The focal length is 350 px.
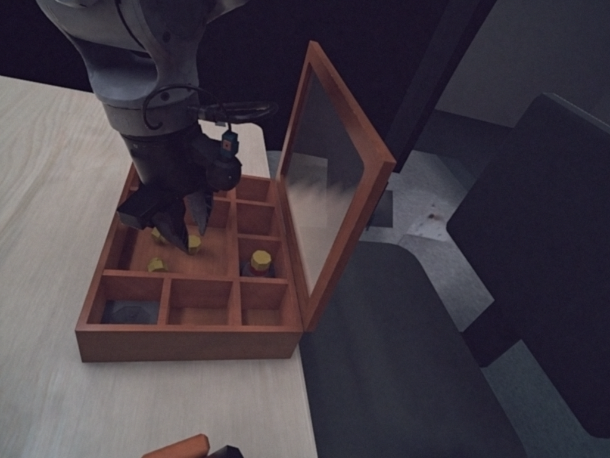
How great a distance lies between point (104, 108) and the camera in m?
0.284

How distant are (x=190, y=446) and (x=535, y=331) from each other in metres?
0.609

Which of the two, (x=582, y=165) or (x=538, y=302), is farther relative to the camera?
(x=538, y=302)

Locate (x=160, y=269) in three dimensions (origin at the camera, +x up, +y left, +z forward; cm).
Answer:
(-4.4, 15.7, 38.5)

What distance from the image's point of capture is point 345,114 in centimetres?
28.6

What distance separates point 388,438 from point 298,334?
0.889ft

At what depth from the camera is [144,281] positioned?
341 millimetres

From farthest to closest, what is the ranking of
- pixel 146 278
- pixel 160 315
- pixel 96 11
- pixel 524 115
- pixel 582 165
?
pixel 524 115
pixel 582 165
pixel 146 278
pixel 160 315
pixel 96 11

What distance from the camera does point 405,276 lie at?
0.759 metres

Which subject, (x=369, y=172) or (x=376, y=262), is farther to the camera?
(x=376, y=262)

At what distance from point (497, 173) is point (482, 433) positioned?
1.436ft

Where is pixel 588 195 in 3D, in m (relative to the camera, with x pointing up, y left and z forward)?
(0.047, -0.404, 0.506)

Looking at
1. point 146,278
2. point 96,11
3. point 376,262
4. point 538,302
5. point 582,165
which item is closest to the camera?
point 96,11

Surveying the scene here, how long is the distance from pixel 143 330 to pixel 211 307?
0.313 ft

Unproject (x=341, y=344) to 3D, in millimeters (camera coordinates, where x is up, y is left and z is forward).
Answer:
(-191, -59, 584)

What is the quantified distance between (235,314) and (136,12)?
24.6 centimetres

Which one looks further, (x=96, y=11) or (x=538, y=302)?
(x=538, y=302)

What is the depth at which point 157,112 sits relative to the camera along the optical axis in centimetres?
27.5

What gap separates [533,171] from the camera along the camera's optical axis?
58.9 centimetres

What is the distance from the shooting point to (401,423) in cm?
51.3

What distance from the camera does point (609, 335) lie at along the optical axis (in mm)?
467

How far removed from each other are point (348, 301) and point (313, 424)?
0.233 metres

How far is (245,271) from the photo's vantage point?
406mm
